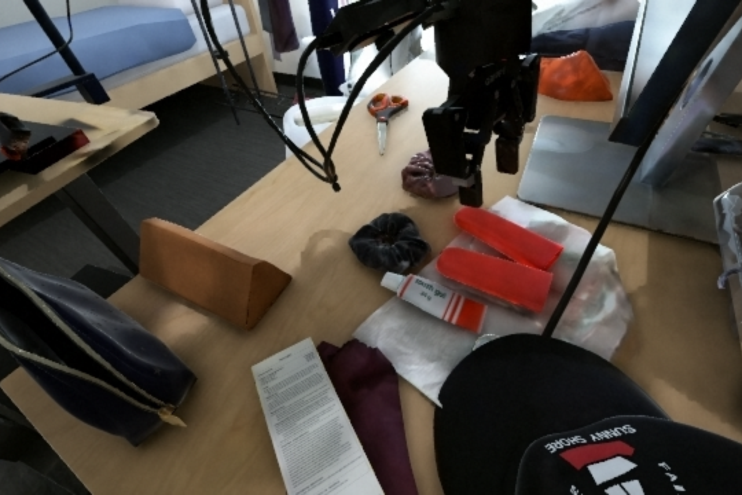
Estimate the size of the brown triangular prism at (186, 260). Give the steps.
Real size ~ 16.5 cm
Edge pixels: (140, 237), (273, 304)
Apparent size = sqrt((273 - 140)**2 + (304 - 237)**2) = 149 px
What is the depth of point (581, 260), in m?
0.27
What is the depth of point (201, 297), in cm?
32.2
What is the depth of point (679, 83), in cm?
16.5
